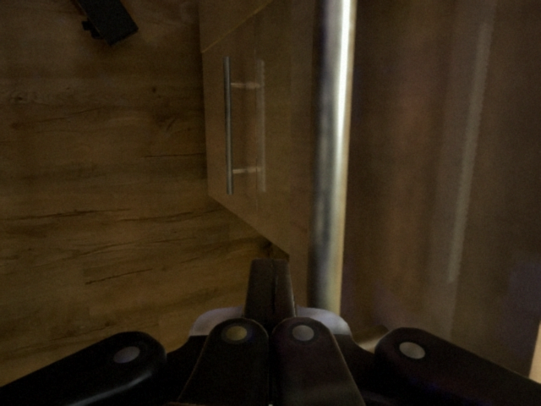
The drawer at (227, 77) is how far from the camera?

480 millimetres

Need the closer of the spot at (128, 246) and the spot at (328, 365) to the camera.

the spot at (328, 365)

Camera-to-spot at (348, 273) range?

135 millimetres

From where the camera is, is the spot at (508, 168) the more distant one compared to the spot at (122, 238)? Answer yes or no.

no

